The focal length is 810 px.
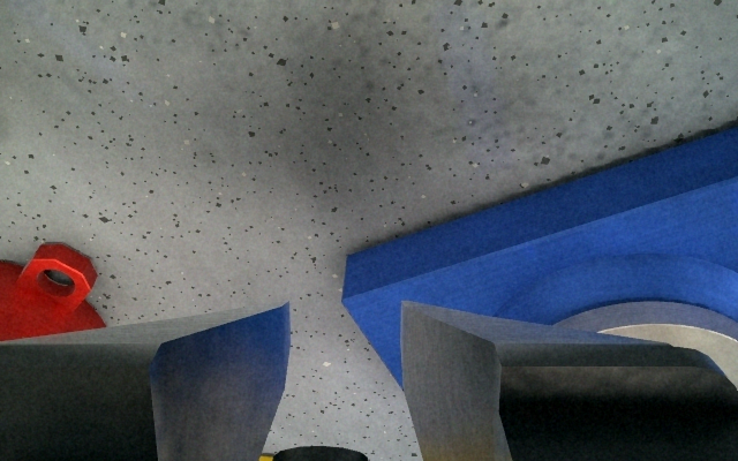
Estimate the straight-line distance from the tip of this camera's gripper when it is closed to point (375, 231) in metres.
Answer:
0.085

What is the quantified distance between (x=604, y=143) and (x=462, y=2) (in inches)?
2.37

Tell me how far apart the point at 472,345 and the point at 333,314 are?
176 mm

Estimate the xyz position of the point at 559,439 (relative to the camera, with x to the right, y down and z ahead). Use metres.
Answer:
(0.021, 0.023, 0.091)

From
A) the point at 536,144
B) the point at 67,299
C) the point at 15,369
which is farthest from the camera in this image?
the point at 67,299

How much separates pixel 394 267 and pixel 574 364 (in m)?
0.151

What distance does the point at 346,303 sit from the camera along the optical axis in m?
0.245

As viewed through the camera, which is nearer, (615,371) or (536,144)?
(615,371)

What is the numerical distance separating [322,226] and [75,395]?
0.166m

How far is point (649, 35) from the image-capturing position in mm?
211

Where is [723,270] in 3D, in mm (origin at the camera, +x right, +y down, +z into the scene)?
(99, 11, 227)

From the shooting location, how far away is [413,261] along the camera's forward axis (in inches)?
9.58

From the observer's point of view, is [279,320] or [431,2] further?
[431,2]

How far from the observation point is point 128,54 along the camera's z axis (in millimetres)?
223

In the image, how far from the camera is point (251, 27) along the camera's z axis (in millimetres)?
216

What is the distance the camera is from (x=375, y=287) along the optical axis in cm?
24.2

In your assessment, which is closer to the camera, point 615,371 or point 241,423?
point 615,371

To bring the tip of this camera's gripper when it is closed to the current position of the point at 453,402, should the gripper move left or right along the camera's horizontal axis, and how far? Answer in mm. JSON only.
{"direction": "right", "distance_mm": 18}

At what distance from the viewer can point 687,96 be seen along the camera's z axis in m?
0.221

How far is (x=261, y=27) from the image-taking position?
215 millimetres

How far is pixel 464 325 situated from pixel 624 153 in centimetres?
13.3

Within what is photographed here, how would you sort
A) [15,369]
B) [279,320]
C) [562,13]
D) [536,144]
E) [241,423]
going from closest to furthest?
[15,369], [241,423], [279,320], [562,13], [536,144]

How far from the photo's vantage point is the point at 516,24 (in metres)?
0.211

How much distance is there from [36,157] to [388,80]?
0.364 feet

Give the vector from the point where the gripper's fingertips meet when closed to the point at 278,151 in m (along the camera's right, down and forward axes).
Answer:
(-0.022, -0.042, 0.066)

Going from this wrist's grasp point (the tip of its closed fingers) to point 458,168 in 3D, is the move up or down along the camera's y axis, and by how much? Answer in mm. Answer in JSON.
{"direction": "up", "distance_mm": 36}

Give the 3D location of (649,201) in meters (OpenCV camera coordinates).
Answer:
(0.075, -0.008, 0.216)
